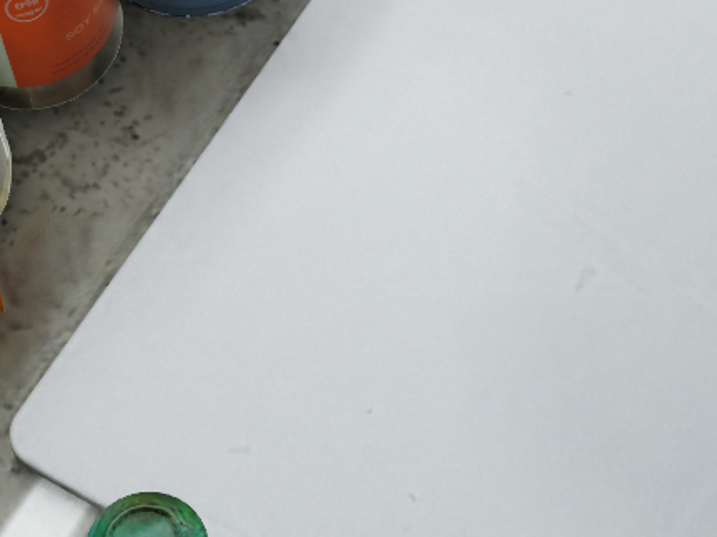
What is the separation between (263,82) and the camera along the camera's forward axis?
4.620 feet

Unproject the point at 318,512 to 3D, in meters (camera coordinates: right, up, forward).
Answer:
(-0.014, -0.088, 1.324)

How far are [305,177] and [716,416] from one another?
0.183m

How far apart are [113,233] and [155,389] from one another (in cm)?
7.3

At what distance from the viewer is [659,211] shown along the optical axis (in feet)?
4.490

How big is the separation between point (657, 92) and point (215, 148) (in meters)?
0.169

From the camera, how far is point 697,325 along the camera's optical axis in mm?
1346

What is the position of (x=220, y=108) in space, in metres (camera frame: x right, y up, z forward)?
(-0.053, 0.061, 1.414)

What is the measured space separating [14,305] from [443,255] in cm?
16.3

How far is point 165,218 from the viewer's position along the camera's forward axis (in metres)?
1.384

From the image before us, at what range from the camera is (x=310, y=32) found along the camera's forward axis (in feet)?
4.648

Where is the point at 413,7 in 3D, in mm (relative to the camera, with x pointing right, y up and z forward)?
(21, 101, 1418)

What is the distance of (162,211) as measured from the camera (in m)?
1.386

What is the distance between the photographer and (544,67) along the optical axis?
140.1 centimetres

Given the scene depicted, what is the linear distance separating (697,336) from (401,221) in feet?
0.393

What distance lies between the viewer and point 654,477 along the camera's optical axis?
1.320 m

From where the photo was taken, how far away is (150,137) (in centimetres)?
141.1
